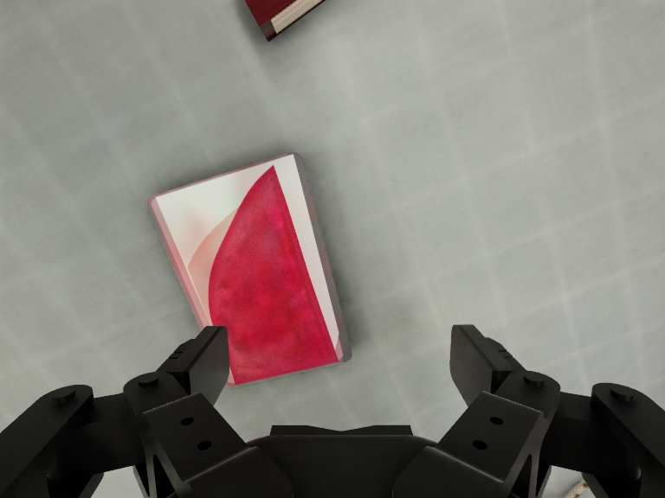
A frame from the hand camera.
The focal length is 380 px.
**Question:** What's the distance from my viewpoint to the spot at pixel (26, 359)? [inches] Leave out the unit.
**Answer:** 8.9

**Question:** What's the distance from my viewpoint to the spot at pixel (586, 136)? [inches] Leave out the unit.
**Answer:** 7.9

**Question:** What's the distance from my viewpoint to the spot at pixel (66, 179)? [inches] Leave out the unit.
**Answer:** 7.5

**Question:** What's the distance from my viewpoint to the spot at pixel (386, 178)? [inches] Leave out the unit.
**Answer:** 7.9

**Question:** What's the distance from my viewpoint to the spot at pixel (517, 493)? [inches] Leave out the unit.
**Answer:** 3.1

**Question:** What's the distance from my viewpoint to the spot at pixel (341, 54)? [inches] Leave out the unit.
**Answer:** 7.1

